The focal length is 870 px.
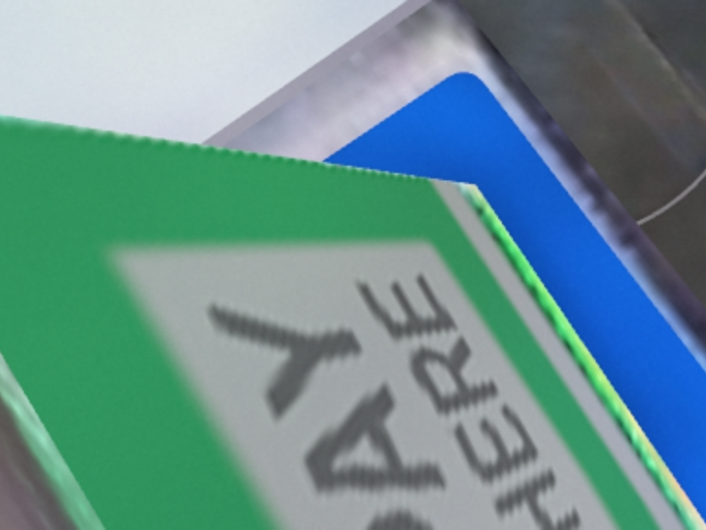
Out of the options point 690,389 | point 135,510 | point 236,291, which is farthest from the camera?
point 690,389

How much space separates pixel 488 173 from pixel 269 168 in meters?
0.071

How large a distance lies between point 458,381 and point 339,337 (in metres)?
0.023

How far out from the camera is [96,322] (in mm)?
83

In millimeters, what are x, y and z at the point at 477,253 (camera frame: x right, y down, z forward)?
(21, -2, 145)

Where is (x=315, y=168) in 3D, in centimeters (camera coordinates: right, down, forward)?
(-0.5, -1.3, 12.2)

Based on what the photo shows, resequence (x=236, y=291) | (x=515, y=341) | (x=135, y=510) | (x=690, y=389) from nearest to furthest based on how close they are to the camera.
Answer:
(x=135, y=510) < (x=236, y=291) < (x=515, y=341) < (x=690, y=389)

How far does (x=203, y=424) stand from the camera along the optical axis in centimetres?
8.6

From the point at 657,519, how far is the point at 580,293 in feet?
0.150

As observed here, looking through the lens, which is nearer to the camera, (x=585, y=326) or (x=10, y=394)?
(x=10, y=394)

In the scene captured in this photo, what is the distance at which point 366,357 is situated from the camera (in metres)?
0.109

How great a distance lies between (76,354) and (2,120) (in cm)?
2.4

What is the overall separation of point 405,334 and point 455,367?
0.010 metres

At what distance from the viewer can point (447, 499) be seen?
0.108 meters

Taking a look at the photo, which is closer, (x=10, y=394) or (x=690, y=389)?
(x=10, y=394)

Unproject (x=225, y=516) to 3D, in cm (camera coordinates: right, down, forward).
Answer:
(-1.2, 2.4, 8.4)

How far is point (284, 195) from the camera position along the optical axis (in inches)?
4.45

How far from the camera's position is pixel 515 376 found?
134 mm

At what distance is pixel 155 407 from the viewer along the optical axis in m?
0.083

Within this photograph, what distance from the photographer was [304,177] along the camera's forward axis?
0.119m

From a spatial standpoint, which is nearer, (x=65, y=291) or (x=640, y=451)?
(x=65, y=291)

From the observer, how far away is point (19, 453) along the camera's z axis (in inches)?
3.26

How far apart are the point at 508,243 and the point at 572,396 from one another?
0.097ft
